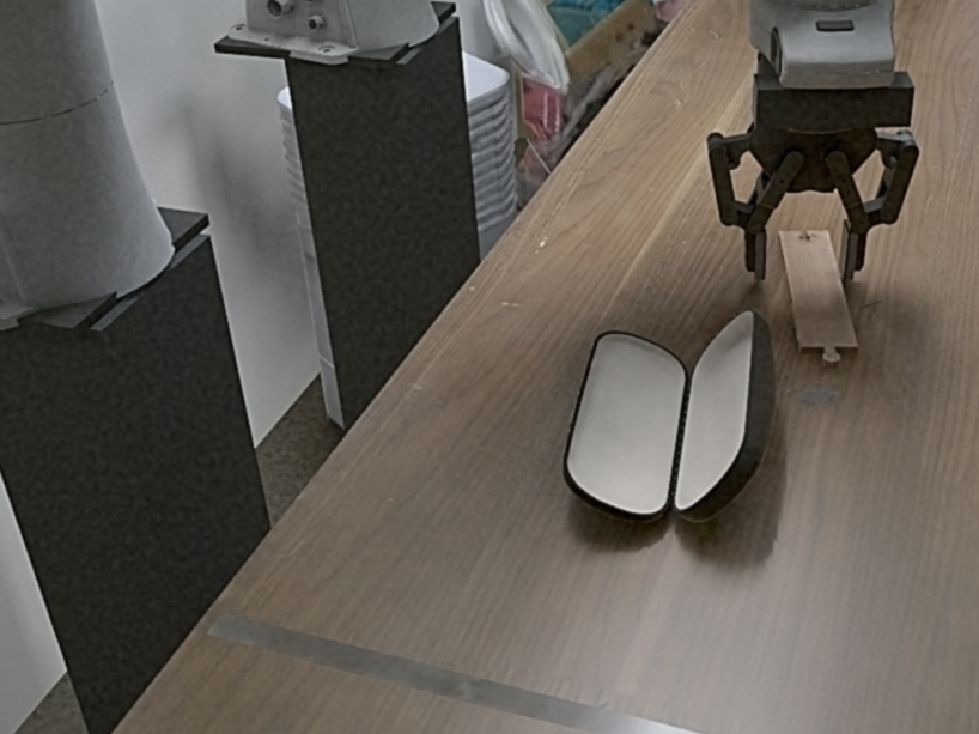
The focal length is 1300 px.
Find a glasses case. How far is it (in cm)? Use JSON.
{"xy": [729, 432], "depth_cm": 75.5}
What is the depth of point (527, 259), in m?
0.95
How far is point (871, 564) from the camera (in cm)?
66.7
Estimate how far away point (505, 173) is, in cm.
202.6
